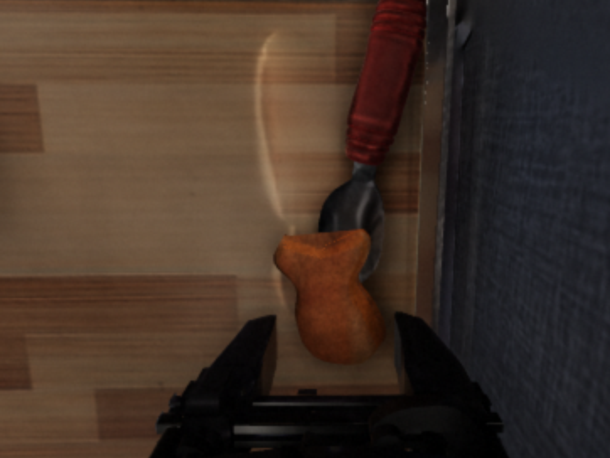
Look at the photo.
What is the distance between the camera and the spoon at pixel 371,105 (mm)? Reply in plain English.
From where the picture was taken, the spoon at pixel 371,105 is about 132 mm away.

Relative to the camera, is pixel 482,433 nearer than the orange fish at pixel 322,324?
yes

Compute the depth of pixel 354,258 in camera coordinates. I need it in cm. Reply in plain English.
From the lens, pixel 354,258 is about 14.8 cm away.

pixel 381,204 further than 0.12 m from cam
yes

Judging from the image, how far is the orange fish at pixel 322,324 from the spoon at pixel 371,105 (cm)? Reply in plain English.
The real-world distance between the orange fish at pixel 322,324 and the spoon at pixel 371,105 is approximately 10.0 cm.

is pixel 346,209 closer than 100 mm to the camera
no

